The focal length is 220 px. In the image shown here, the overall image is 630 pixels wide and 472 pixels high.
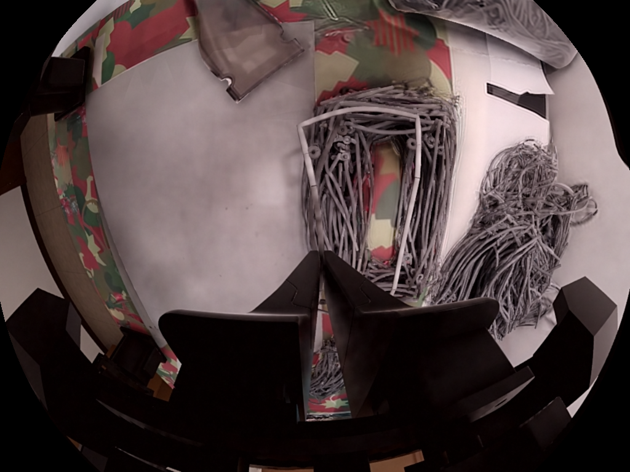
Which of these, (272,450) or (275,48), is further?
(275,48)

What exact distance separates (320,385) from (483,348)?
10.57 inches

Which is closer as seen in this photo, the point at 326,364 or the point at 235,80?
the point at 235,80

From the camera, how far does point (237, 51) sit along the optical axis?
0.100m

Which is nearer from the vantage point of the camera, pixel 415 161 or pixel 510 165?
pixel 415 161

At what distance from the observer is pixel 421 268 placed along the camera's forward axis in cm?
14.3

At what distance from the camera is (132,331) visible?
0.710 feet

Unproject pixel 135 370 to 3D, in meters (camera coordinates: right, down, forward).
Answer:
(-0.230, 0.171, 0.179)

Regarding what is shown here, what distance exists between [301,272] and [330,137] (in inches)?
2.77

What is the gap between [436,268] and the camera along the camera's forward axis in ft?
0.526

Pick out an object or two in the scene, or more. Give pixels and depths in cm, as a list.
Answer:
- translucent grey strip (238, 42): 9.6 cm

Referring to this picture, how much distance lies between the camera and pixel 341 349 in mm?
73

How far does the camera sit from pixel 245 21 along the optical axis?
89 mm

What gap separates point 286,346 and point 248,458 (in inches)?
1.35

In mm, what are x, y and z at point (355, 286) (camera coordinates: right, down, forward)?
(13, 16, 69)

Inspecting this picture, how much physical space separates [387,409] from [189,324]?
0.044 metres

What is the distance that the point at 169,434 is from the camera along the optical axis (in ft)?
0.071

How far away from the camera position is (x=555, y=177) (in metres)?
0.095
